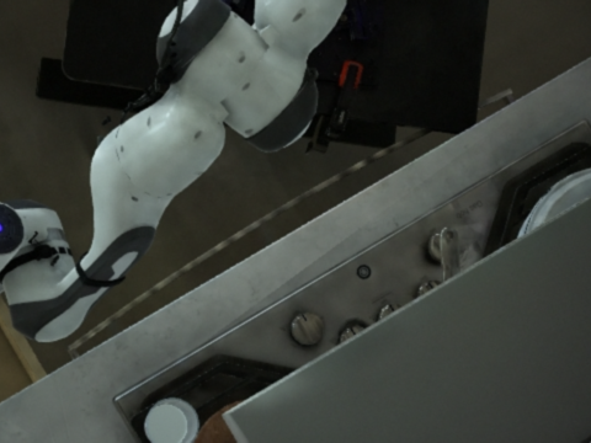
**In this image, is the black stove grate at (245,373) over 2 m away from the camera? (Y/N)**
Y

**In this image, is the hob knob at (304,326) over 2 m away from the camera? (Y/N)**
Y

**In this image, is the long thin beige strip at (408,139) over 2.2 m away from the camera? (Y/N)**
Y

**In this image, is the spot at pixel (395,107) over 10 m away from the camera? (Y/N)**
N

